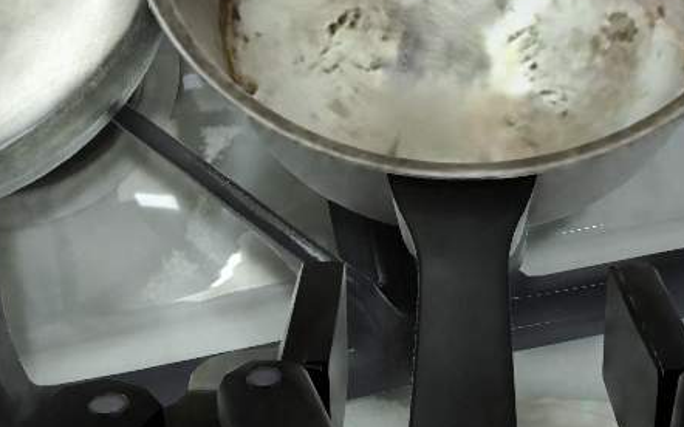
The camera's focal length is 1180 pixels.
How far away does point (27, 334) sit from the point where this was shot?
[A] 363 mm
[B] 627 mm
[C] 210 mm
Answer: [A] 363 mm
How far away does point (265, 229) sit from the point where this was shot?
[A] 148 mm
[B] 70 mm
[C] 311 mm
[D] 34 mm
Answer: [C] 311 mm
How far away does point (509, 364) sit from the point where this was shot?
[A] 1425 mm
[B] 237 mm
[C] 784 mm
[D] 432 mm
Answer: [B] 237 mm
